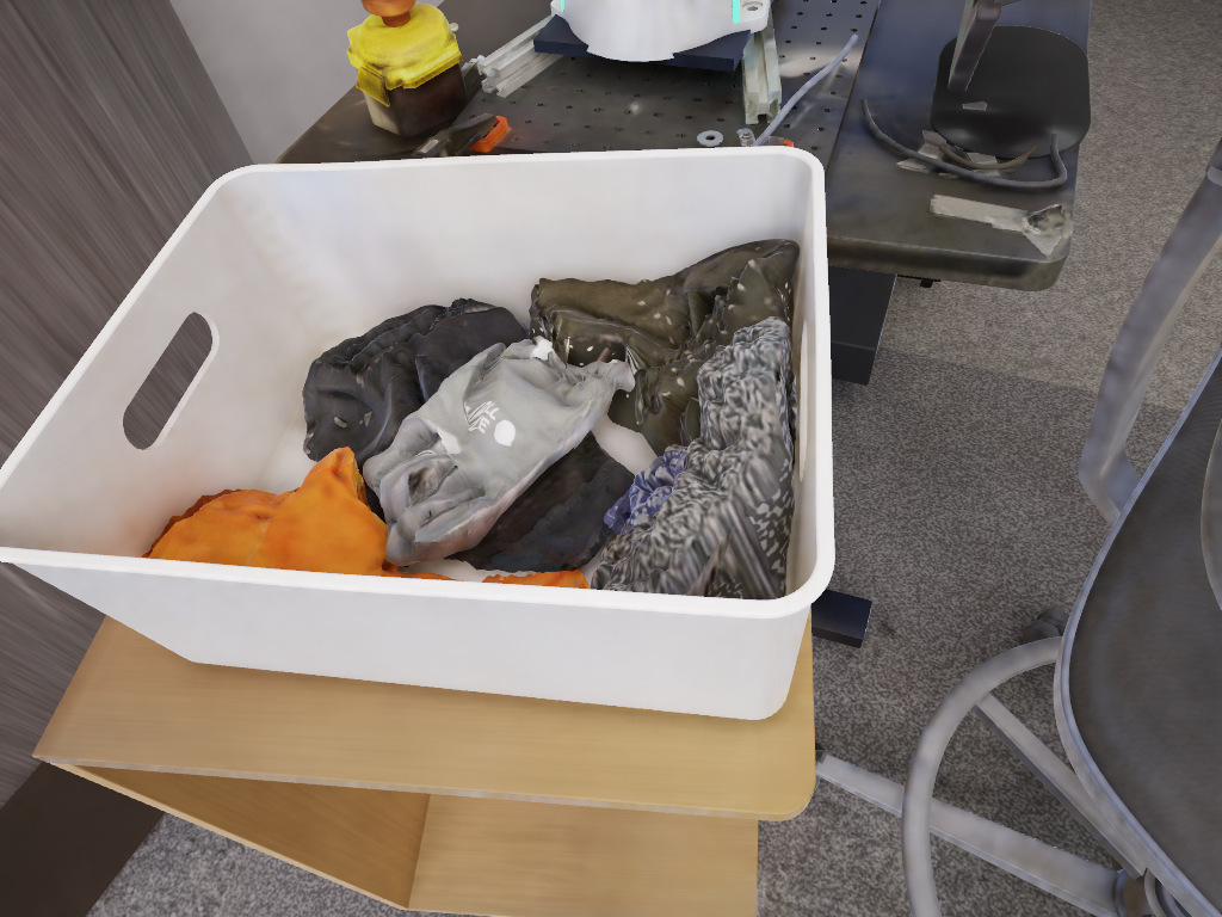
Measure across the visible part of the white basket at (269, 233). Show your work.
Real span ≈ 39.6 cm
Edge pixels: (15, 448), (831, 431)
Apparent span = √((831 - 15)² + (448 - 431)²) = 816 px
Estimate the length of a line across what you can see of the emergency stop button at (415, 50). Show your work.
Real span ≈ 10.3 cm
Edge pixels: (382, 127), (435, 7)
Apparent span = √((435 - 382)² + (127 - 7)²) = 131 px
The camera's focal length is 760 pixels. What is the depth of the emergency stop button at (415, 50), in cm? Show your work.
Depth = focal length · real span / apparent span = 760 · 10.3 / 131 = 59.8 cm
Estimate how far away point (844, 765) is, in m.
0.930
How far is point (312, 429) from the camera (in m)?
0.556
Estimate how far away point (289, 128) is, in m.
1.115
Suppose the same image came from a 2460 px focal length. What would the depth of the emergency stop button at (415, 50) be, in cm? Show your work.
Depth = focal length · real span / apparent span = 2460 · 10.3 / 131 = 193.4 cm
